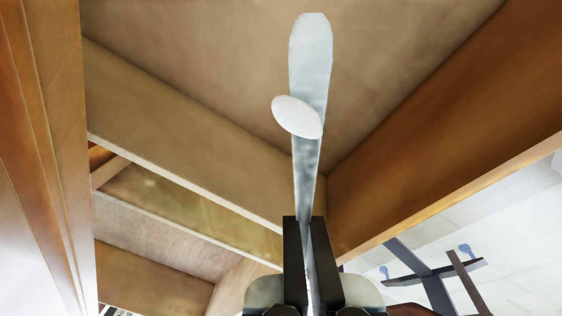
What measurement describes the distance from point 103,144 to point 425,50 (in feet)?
1.031

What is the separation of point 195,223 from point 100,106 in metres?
0.158

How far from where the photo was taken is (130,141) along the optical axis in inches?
7.05

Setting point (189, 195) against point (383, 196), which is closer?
point (383, 196)

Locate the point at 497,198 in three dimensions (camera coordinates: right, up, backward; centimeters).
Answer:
(111.0, -21.0, -101.6)

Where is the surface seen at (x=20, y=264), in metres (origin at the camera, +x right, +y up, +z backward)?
(-0.102, -0.041, -0.077)

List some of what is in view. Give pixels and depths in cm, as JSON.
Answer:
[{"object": "pumpkin seed", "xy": [297, 112], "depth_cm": 6.3}]

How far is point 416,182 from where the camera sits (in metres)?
0.157

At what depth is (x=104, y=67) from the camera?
0.226 metres

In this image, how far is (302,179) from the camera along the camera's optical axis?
0.252 feet

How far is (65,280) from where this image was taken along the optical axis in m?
0.208

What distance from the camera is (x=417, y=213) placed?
0.474ft

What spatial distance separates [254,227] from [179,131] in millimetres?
167

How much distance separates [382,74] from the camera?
217mm

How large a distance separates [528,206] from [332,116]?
4.758 feet

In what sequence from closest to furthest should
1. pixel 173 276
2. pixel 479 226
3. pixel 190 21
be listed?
pixel 190 21, pixel 173 276, pixel 479 226

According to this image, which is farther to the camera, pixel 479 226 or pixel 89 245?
pixel 479 226

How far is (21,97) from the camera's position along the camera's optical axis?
87 millimetres
